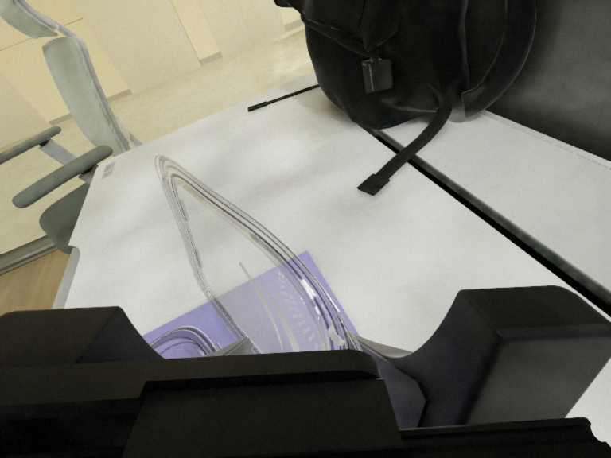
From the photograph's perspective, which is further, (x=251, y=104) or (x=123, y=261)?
(x=251, y=104)

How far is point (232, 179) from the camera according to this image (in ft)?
1.836

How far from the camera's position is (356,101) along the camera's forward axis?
1.765 ft

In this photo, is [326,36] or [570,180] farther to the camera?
[326,36]

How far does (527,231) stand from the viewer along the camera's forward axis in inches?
12.58

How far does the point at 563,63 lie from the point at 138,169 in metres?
0.791

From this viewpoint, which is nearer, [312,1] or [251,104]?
[312,1]

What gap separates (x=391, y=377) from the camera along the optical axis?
0.084 metres

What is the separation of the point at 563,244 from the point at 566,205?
5.8 cm

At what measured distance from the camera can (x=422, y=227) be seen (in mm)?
362

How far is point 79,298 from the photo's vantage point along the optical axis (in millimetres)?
444

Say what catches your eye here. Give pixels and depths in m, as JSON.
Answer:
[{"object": "clear plastic container", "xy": [289, 295], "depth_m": 0.134}, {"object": "chair", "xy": [87, 102], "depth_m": 1.271}, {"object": "black bag", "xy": [356, 68], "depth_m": 0.502}]

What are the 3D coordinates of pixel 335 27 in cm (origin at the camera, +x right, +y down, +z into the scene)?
(4.5, -30.1, 44.8)

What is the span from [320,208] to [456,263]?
19.4 cm

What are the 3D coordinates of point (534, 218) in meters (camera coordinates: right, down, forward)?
(0.250, -0.012, 0.329)

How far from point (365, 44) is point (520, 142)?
255 millimetres

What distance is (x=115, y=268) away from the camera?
470mm

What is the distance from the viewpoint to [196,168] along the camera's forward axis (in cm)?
63.0
